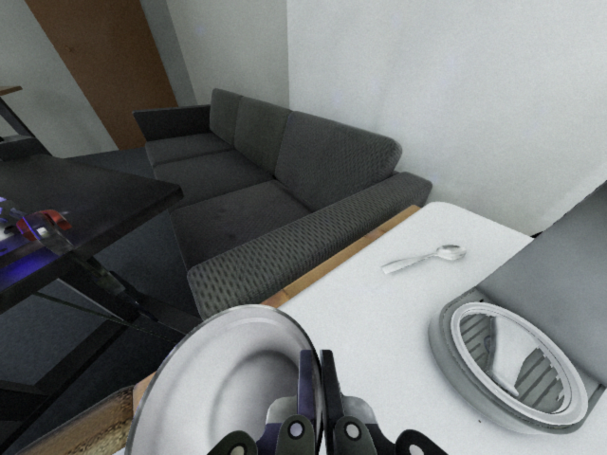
Query: What depth would a depth sensor at the camera report for the silver spoon near (449, 253) in cm?
Result: 30.7cm.
Query: How far from the camera would you say the surface at (188, 162) is in cm?
Result: 114.7cm.
Query: distance camera the surface at (422, 296)
(Unit: cm)
Result: 25.0cm.
Query: Give me the range from the camera to the surface at (541, 242). (Unit: cm)
Result: 16.8cm.
Query: What is the distance between the camera and the surface at (252, 315) in cm?
Result: 12.6cm.
Query: Which one is deeper in the image, the surface at (215, 221) or the surface at (175, 263)?
Result: The surface at (175, 263).
Query: Need depth of the surface at (172, 336) from the camera. (Unit: cm)
Result: 81.0cm.
Query: Report the point-to-point distance between the silver spoon near (449, 253) and the surface at (215, 221). (Unit: cm)
Result: 72.6cm.
